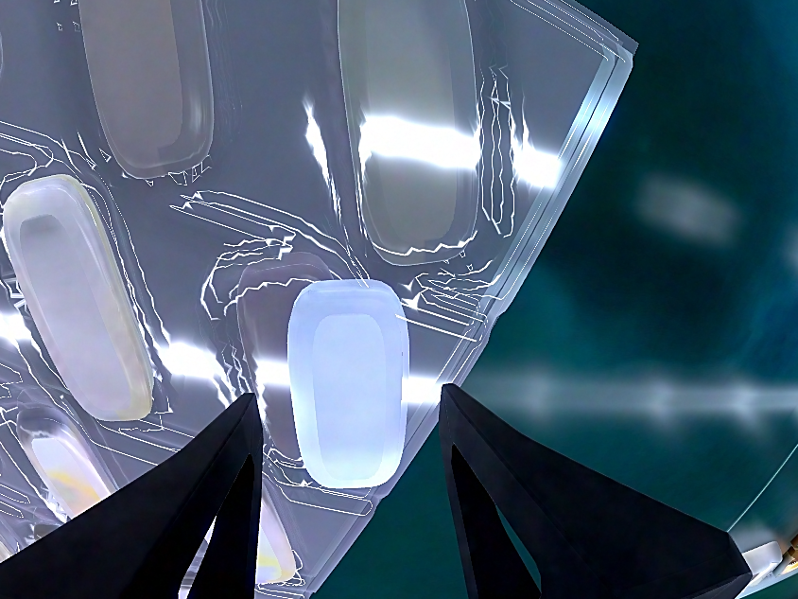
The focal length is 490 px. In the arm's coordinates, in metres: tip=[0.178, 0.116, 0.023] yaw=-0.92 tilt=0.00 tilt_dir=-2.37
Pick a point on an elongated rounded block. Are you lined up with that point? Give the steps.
Elongated rounded block: pixel (43, 265)
Where the gripper would land: (348, 390)
Error right in the image ≈ -0.072 m
Error up in the image ≈ 0.038 m
Image right, in the arm's axes = (cos(yaw), sin(yaw)) = (cos(-0.92), sin(-0.92)) = (0.606, -0.796)
Image up, in the arm's axes = (-sin(yaw), cos(yaw)) = (0.796, 0.606)
Move = error right × image right + error up × image up = -0.072 × (0.606, -0.796) + 0.038 × (0.796, 0.606) = (-0.013, 0.080) m
Target = tip + move = (0.178, 0.116) + (-0.013, 0.080) = (0.165, 0.196) m
Distance to move = √((-0.013)² + 0.080²) = 0.081 m
Lined up (within 0.02 m)? 0.081 ≥ 0.02, so no
